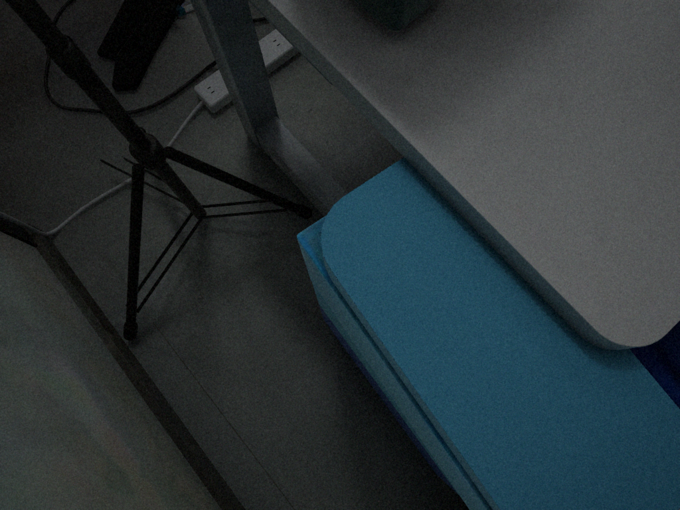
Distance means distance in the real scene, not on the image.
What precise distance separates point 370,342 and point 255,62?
1.651 feet

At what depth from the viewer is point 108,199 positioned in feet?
2.989

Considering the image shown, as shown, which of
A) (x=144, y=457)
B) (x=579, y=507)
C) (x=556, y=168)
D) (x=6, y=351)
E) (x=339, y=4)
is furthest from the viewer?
(x=144, y=457)

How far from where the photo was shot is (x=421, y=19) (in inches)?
14.86

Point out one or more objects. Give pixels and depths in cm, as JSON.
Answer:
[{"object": "light blue block", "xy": [410, 311], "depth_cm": 34.3}]

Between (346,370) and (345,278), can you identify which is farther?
(346,370)

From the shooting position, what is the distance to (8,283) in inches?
25.34

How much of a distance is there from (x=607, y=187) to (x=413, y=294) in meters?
0.152

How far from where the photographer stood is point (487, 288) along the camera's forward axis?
346mm

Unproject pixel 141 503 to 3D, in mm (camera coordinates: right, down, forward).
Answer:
(-217, 272, 541)

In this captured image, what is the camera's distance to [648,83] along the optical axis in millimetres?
361

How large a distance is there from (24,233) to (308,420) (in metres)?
0.564

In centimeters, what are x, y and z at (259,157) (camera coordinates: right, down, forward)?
(-15.0, -18.3, 93.0)

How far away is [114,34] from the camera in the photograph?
3.248 ft

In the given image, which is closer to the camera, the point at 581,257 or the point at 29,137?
the point at 581,257

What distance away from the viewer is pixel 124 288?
867mm

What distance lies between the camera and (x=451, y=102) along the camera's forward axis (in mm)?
358

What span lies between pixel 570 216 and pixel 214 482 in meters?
0.643
